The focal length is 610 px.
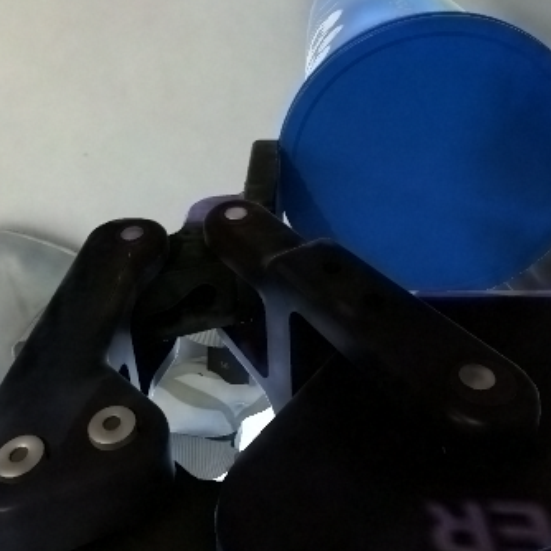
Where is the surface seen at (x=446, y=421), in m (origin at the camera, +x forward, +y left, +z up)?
(0.070, -0.018, -0.014)

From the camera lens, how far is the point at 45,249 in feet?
1.446

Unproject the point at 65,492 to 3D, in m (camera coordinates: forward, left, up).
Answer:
(0.069, 0.021, -0.021)

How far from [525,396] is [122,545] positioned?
0.046 metres

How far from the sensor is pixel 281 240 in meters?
0.105

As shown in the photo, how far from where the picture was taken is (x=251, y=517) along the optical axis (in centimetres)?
6.8

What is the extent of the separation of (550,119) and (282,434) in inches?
4.23

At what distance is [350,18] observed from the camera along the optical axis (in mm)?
197

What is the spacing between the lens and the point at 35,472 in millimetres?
70

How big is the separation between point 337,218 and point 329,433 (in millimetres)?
91

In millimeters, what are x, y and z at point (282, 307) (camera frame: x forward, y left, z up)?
(95, -1, -4)

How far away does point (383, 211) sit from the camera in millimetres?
158

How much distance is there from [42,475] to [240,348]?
5.2cm

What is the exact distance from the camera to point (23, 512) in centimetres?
6.7

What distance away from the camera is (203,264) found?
0.366 feet

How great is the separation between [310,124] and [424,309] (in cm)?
7.5

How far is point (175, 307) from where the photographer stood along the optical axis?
115 mm
